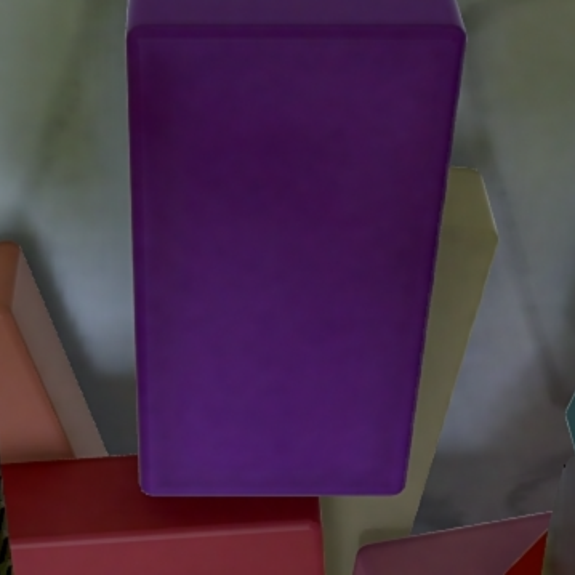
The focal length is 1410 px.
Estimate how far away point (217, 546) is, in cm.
15.9
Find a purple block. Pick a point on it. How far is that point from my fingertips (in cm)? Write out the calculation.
Where the fingertips would meet: at (276, 471), depth ≈ 12.0 cm
Purple block: at (309, 249), depth ≈ 13.4 cm
Forward = object depth - fingertip depth = 13.4 - 12.0 = 1.4 cm
Right of the fingertips ≈ 0.4 cm
Down from the fingertips ≈ -1.8 cm
Distance = √(forward² + right² + down²) = √(1.4² + 0.4² + (-1.8)²) = 2.3 cm
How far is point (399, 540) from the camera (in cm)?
17.6
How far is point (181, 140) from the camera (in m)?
0.13
